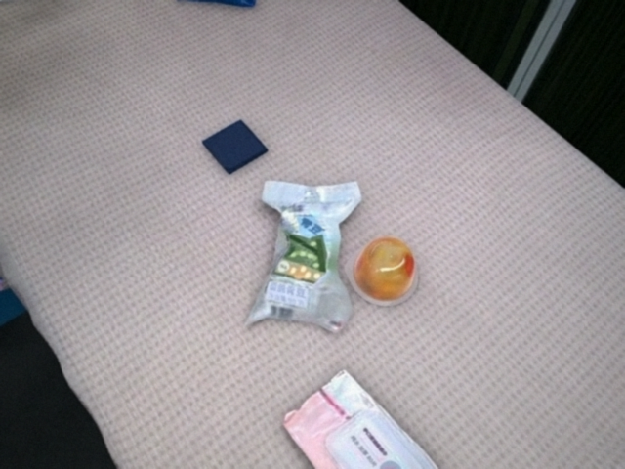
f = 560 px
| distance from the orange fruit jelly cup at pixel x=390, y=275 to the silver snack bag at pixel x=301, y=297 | 10.6 centimeters |
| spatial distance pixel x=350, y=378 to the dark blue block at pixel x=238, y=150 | 33.7 centimeters |
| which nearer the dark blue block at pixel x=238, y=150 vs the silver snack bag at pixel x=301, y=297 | The silver snack bag |
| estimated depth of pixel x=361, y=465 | 56.2 centimeters |
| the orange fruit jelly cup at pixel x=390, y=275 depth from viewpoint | 64.1 centimeters |
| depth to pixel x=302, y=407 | 60.2 centimeters |
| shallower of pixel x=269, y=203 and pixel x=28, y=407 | Pixel x=269, y=203 |
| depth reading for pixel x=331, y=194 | 71.2 centimeters |
